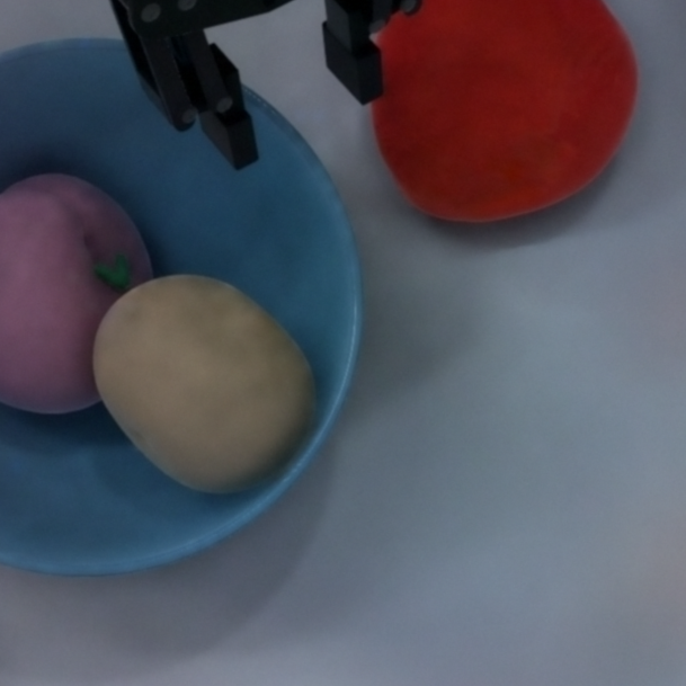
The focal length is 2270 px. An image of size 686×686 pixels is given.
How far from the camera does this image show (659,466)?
0.700m

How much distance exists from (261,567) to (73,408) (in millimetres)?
80

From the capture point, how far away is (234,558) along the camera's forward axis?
0.691 m

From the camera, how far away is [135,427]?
0.628 meters

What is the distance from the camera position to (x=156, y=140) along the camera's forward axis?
67.9 cm

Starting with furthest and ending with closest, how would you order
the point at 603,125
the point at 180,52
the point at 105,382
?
the point at 603,125 → the point at 105,382 → the point at 180,52

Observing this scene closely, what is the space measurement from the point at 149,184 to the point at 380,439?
0.105 metres

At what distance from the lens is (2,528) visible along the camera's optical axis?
646 mm

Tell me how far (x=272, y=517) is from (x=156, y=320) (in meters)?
0.099

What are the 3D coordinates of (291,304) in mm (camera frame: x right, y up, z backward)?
(-15, 11, -677)

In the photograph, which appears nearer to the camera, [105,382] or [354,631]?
[105,382]

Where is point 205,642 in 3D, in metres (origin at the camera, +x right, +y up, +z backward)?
(-0.042, -0.091, -0.687)

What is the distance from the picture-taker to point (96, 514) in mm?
668

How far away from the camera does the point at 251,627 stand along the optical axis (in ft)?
2.258

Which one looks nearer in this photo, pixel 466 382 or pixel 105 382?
pixel 105 382

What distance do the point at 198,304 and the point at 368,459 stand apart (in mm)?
101

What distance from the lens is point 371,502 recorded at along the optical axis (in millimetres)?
695
